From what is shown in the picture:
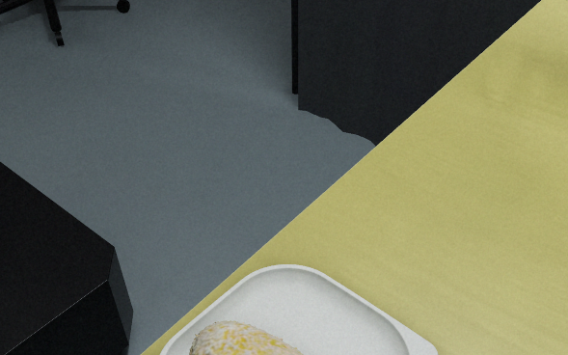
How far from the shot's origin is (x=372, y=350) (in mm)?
393

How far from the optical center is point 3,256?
1140 mm

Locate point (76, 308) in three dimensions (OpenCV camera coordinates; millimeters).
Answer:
(-376, 237, 1055)

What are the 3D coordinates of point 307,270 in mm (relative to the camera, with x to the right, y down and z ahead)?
(18, 70, 437)

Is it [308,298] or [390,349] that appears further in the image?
[308,298]

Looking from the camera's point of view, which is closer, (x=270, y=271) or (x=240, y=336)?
(x=240, y=336)

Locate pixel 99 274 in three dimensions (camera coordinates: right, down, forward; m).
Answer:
(-0.348, 0.183, 1.100)

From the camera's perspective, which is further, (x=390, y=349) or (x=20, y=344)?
(x=20, y=344)

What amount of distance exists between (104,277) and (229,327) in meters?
0.794

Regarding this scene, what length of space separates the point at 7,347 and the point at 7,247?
24.6 cm

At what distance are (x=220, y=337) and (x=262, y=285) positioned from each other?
0.270ft

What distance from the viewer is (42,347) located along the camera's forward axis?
1029 millimetres

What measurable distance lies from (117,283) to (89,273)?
0.238 feet

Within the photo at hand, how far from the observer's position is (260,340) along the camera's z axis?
1.163 ft

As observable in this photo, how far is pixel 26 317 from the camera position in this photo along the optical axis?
1026 millimetres

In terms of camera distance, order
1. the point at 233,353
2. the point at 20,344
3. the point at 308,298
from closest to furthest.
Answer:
the point at 233,353
the point at 308,298
the point at 20,344

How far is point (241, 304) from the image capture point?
1.389 ft

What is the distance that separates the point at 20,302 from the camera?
1.052 m

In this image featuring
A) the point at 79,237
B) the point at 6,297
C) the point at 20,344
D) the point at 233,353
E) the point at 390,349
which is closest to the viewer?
the point at 233,353

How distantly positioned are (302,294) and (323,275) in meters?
0.021

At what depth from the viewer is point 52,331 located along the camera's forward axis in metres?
1.031

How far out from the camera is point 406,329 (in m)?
0.395

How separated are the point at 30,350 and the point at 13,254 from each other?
0.726 feet
